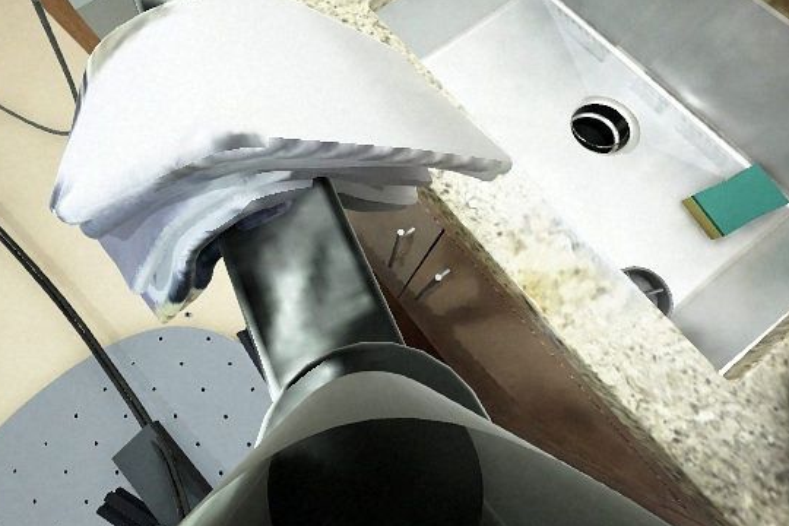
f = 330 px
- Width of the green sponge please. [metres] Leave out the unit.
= 0.067
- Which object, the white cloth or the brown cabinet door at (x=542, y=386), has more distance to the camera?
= brown cabinet door
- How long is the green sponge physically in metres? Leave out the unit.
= 0.115
